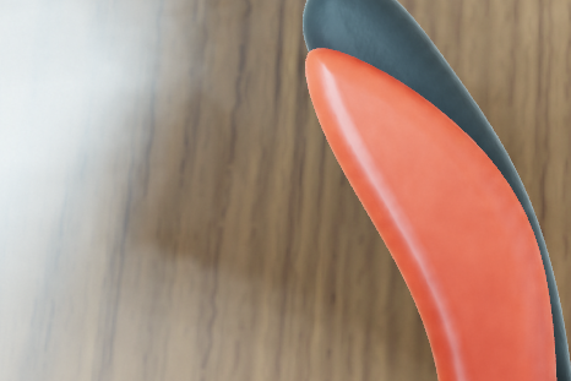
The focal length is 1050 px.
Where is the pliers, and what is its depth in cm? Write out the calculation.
Pixel: (452, 261)
Edge pixels: (402, 275), (541, 232)
Span in pixels = sqrt((541 - 402)**2 + (275 - 232)**2) = 145 px
Real span ~ 1.2 cm
Depth = focal length * real span / span in pixels = 1050 * 1.2 / 145 = 8.7 cm
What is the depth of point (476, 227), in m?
0.084
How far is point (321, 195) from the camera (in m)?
0.177
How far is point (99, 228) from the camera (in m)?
0.181
